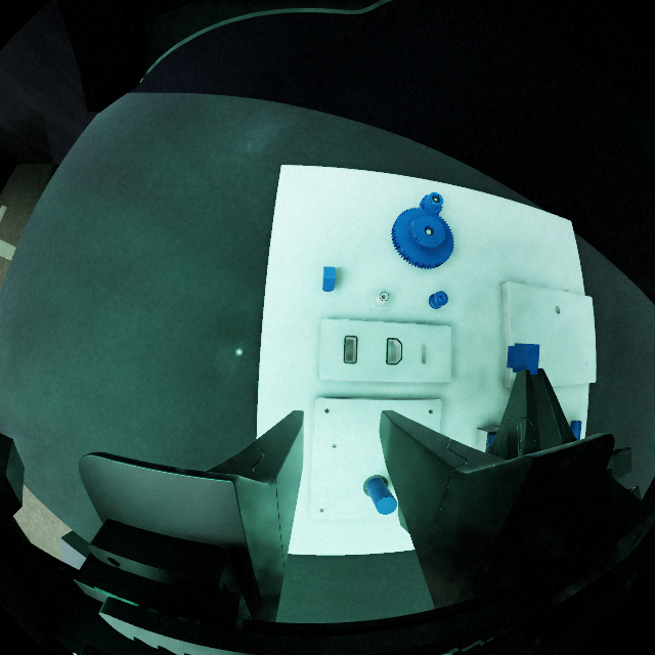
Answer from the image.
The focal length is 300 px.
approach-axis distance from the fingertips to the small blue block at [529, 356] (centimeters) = 6
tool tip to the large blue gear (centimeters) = 19
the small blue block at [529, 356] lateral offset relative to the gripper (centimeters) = right by 14
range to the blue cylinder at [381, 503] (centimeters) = 19
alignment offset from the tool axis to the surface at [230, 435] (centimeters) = left by 8, then down by 8
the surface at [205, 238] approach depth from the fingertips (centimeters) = 18
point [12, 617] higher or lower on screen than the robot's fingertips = lower
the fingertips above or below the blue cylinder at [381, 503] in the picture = above
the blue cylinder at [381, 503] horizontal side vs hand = right
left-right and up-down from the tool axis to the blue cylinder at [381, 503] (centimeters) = right by 4, then down by 10
